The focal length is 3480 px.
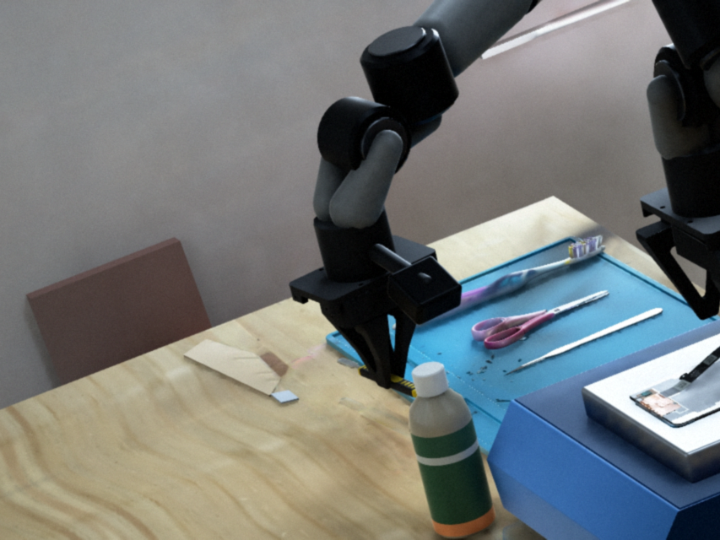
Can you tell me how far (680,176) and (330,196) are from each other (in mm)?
405

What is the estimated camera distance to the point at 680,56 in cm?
225.3

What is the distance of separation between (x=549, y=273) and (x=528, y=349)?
150 millimetres

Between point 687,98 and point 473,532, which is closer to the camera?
point 687,98

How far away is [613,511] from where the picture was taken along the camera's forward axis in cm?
236.7

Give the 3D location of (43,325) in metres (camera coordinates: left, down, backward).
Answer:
(0.298, 0.052, -3.275)

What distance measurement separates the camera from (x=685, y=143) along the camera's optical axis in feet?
7.613

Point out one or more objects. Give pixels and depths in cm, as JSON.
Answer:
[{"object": "pink scissors", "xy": [505, 330], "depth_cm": 285.2}, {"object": "silver metal scalpel", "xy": [600, 333], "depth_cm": 280.4}]

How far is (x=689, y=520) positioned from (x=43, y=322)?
1103 millimetres

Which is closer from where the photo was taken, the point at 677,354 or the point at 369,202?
the point at 677,354

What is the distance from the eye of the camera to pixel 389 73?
264.7cm

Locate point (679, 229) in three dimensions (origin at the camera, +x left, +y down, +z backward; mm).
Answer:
(-216, -27, -2351)

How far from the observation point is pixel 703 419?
236.4 centimetres

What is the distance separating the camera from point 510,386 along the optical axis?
2.758 metres

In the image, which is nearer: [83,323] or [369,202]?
[369,202]

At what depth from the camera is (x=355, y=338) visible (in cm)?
272.0

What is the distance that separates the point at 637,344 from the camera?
2773 mm

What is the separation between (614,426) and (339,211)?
1.096 ft
